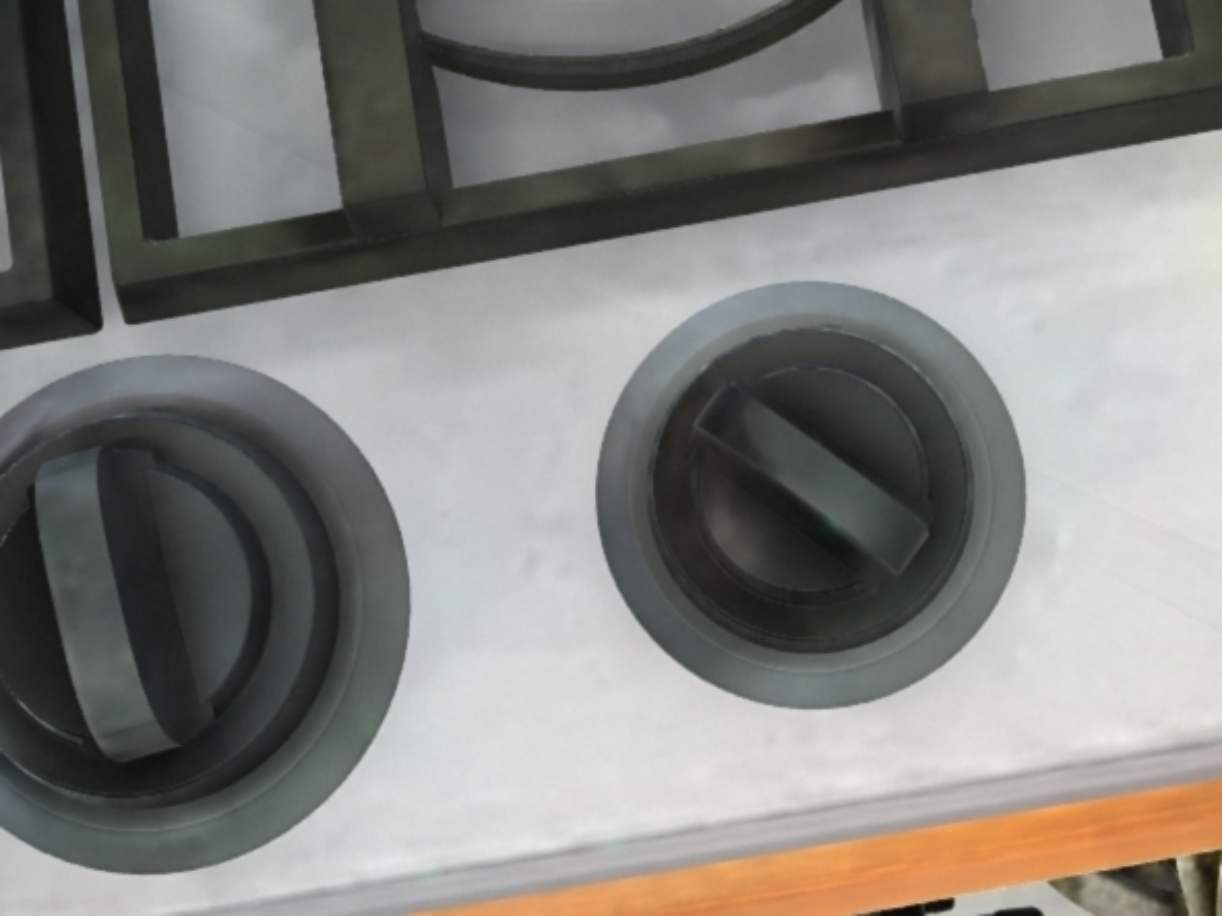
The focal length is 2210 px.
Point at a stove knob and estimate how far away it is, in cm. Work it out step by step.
Location: (784, 470)
Endpoints: (647, 490), (973, 490)
Size in the image = 973 - 647 = 326 px
True size ≈ 3.7 cm
Distance from the camera = focal length · true size / size in the image = 2210 · 3.7 / 326 = 25.1 cm
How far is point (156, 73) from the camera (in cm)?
27.7
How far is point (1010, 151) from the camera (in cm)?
26.4
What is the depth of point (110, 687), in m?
0.24
